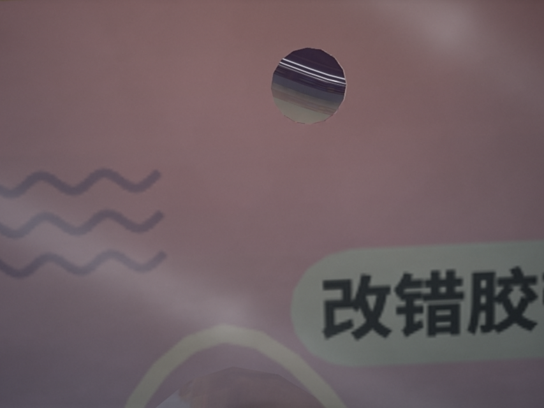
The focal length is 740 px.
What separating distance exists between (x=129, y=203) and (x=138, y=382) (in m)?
0.018

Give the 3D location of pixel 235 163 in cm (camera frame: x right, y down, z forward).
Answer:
(-0.4, -0.4, 7.0)

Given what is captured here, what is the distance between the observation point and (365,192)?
0.071 m

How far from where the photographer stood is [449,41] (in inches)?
2.71

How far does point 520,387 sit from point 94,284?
44 millimetres

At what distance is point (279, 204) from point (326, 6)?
19 millimetres

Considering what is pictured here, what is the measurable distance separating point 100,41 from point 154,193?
0.015m

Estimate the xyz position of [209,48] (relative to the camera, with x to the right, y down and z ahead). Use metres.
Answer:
(-0.006, -0.014, 0.068)

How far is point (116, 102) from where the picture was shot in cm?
6.9

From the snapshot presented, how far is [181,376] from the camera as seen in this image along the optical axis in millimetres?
74

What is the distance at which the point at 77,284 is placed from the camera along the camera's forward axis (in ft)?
0.237

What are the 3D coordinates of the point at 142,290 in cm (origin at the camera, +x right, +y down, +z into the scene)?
(-1.3, 0.9, 7.2)

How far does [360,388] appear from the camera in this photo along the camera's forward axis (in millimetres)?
75

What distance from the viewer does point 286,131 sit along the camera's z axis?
70 mm

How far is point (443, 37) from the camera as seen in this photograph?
69mm

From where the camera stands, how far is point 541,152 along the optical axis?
0.234ft
